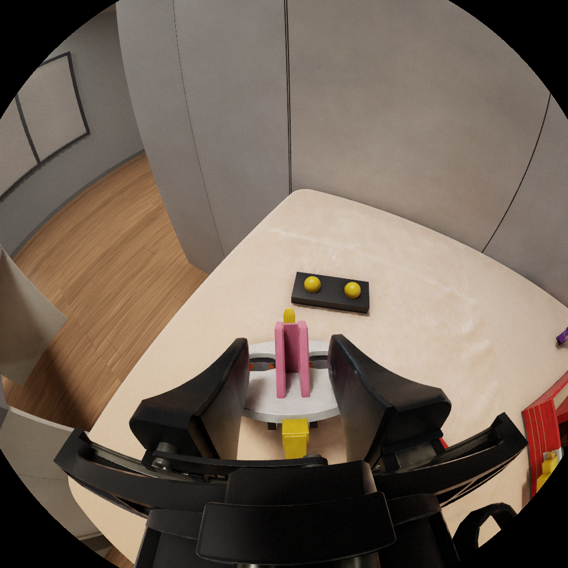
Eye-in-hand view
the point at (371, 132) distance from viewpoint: 279 mm
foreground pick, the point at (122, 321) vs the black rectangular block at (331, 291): The black rectangular block at (331, 291)
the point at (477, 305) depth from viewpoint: 231 mm
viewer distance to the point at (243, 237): 732 mm
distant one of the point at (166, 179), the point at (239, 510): The point at (166, 179)
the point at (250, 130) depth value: 399 mm
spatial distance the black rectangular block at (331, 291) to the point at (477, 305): 218 mm
